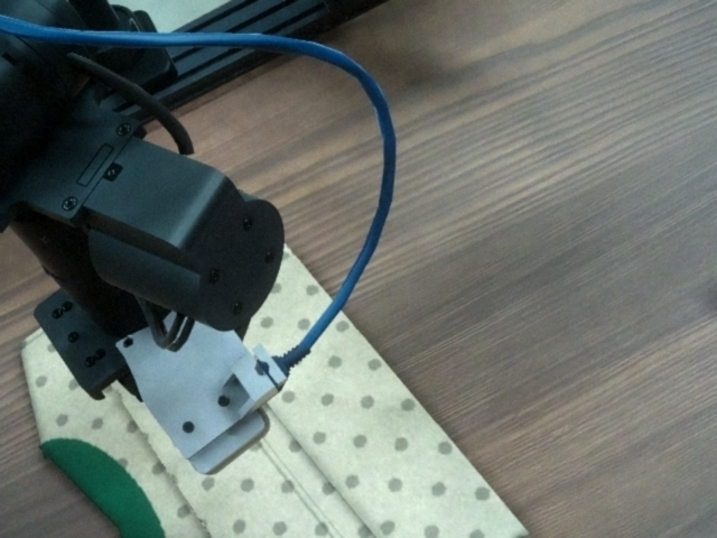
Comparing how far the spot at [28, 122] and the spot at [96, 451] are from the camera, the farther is the spot at [96, 451].
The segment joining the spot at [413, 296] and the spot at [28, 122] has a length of 348 millimetres.
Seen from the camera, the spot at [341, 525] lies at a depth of 647 millimetres.
